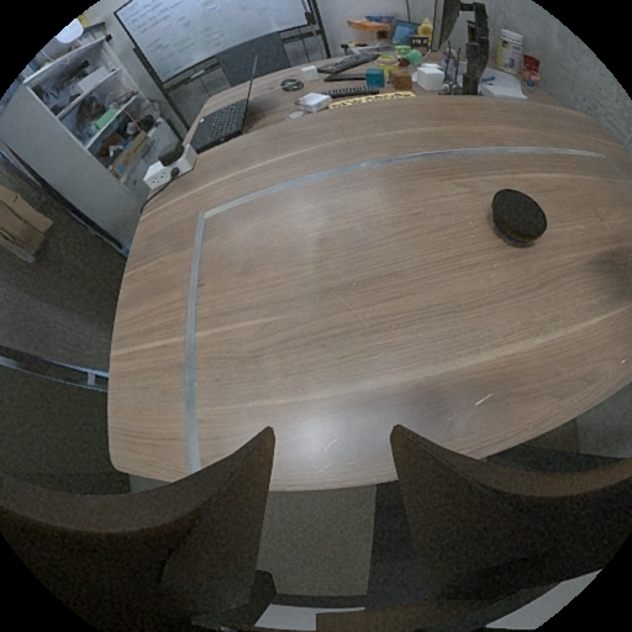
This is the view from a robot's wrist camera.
How far does the camera sit from the white power strip near (189, 156) in centimetres? Format: JSON
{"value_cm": 51.9}
Quick one: depth of the black laptop near (214, 126) in centimetres? Format: JSON
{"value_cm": 68.6}
How far is the keyboard near (367, 58) to the black laptop near (214, 126) in centimetres? Format: JSON
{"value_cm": 70.2}
Please tell me the depth of the keyboard near (367, 58) as seen from the camera. Answer in centimetres. Format: JSON
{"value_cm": 70.7}
The white power strip near (189, 156) is how far from the point at (301, 195) in centimetres? Format: JSON
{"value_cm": 36.8}
Would you say the point at (301, 195) is behind the point at (312, 87), depth-wise, from the camera's view? Format: JSON
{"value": false}
How distant is the point at (280, 558) from the point at (411, 420) in centimetres? Format: JSON
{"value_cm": 127.7}
Relative to the point at (309, 233), how far back does the point at (77, 180) sit in centimetres? Format: JSON
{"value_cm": 63.0}
